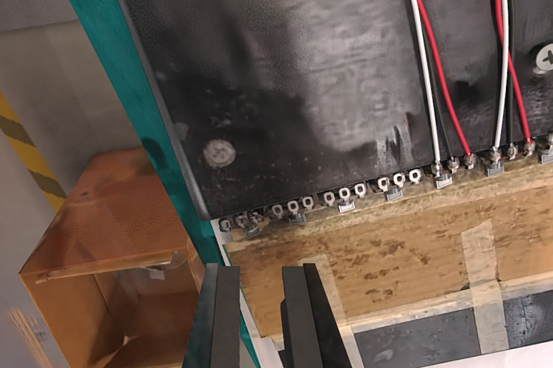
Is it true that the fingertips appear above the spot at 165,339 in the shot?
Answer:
Yes
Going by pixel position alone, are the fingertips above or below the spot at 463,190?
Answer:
Below
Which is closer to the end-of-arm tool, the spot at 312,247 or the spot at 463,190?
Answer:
The spot at 312,247
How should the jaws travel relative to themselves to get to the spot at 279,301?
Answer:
Right by 9 millimetres / down by 20 millimetres / forward by 18 millimetres
